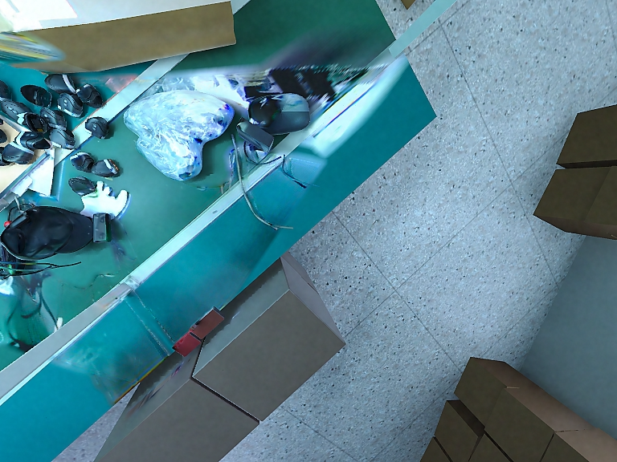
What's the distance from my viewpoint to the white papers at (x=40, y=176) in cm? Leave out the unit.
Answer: 69.0
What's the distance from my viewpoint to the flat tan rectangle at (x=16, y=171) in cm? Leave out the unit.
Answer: 67.0
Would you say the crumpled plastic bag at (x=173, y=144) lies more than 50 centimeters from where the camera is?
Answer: yes
